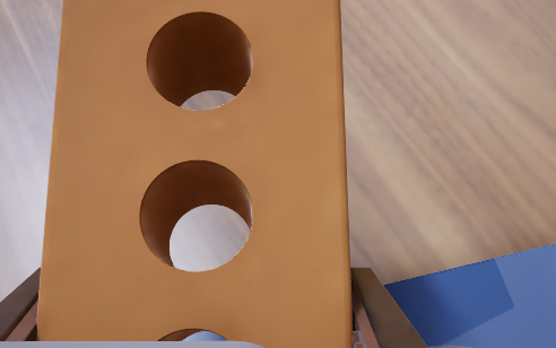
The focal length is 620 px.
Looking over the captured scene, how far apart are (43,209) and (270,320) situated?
0.173 meters

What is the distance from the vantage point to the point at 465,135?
10.14 inches

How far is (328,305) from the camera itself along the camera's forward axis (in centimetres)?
10.3

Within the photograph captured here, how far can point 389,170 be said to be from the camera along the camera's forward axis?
0.825ft

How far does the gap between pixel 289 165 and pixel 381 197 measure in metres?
0.143

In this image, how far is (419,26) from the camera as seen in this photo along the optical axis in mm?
282

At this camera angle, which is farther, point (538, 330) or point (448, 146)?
point (448, 146)

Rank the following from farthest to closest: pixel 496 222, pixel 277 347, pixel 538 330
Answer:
pixel 496 222 > pixel 538 330 > pixel 277 347

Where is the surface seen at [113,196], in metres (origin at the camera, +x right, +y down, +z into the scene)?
(-0.028, 0.004, 0.106)

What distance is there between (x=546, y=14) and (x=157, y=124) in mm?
232

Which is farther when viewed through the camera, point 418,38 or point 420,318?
point 418,38

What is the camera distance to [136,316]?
0.332 ft

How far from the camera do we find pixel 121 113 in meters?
0.110

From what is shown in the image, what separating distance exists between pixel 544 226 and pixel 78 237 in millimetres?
192

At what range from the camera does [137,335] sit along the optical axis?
0.101 meters

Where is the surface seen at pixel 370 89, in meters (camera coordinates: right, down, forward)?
(0.039, -0.036, 0.268)

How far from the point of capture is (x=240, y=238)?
0.787 ft
